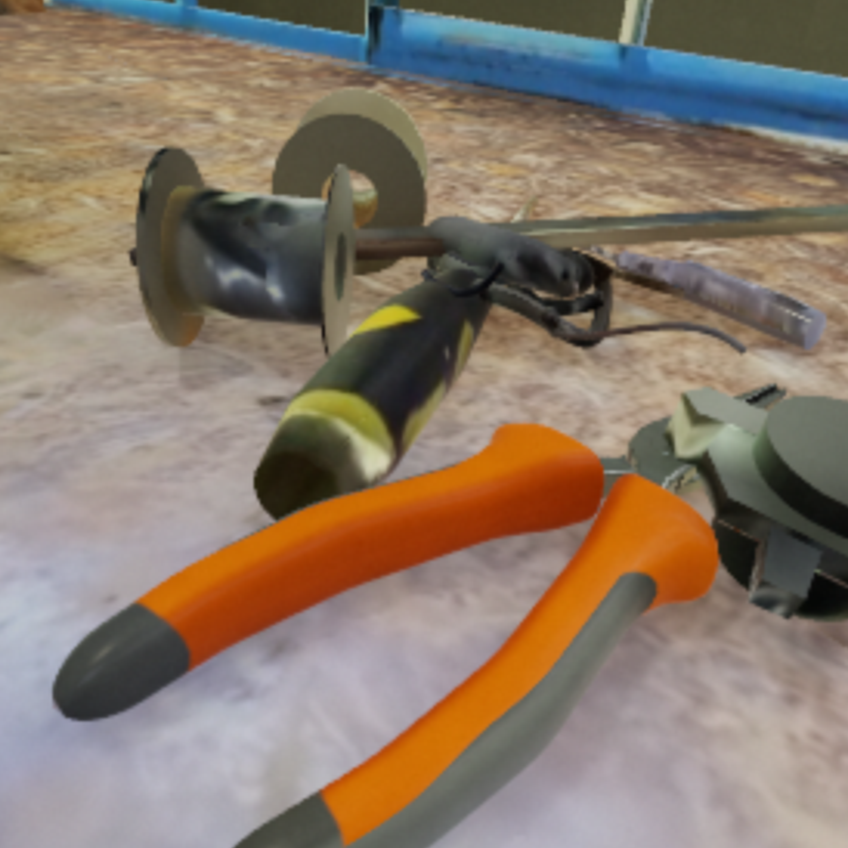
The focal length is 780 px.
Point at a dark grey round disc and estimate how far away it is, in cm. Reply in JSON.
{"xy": [784, 530], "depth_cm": 13.9}
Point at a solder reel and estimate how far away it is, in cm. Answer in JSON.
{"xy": [295, 276], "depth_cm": 20.1}
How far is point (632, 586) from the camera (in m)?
0.135
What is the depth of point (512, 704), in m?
0.111
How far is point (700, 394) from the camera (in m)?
0.164
